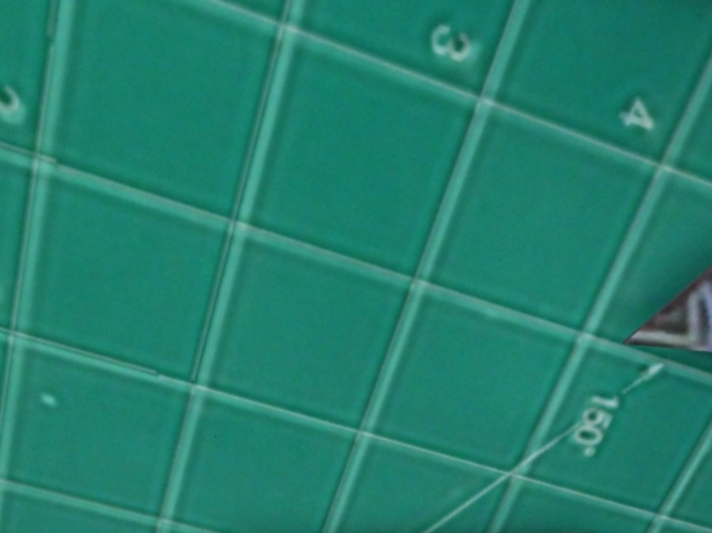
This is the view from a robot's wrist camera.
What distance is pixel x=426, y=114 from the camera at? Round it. 7 centimeters, roughly.
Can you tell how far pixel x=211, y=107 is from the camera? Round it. It's roughly 8 centimeters from the lens.
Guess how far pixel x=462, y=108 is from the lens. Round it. It's about 7 centimeters away.
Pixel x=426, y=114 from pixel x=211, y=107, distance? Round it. Roughly 3 centimeters in a straight line.
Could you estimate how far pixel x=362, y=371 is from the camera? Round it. Roughly 9 centimeters.
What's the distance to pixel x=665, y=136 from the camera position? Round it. 7 centimeters.
